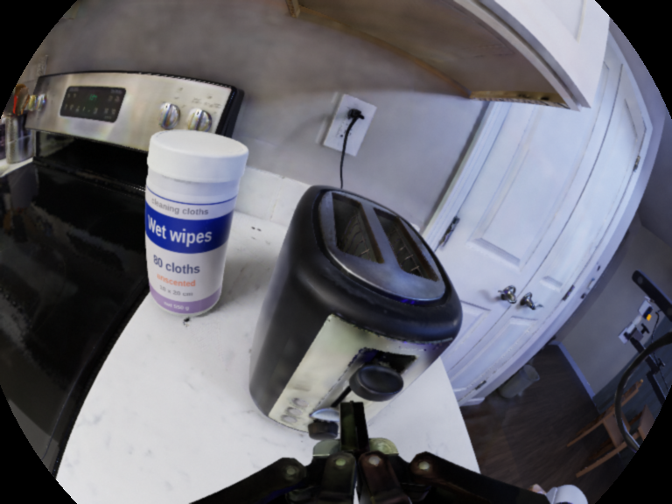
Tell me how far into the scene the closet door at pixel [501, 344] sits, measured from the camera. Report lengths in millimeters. ~954 mm.
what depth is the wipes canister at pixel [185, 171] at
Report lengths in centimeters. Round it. ~18 cm.
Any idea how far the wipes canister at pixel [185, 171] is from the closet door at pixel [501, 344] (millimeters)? ~1312 mm.
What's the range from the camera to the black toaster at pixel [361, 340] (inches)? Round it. ~5 in.
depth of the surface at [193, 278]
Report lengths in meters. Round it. ~0.25 m.
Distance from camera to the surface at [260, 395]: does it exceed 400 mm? No.
